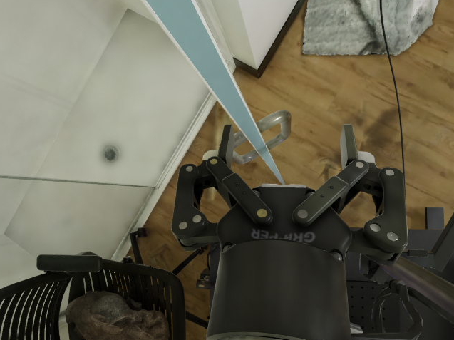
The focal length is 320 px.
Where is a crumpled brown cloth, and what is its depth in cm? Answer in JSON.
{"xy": [132, 329], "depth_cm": 112.8}
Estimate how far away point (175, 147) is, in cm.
173.1
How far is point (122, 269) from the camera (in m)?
1.231
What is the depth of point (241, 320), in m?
0.143
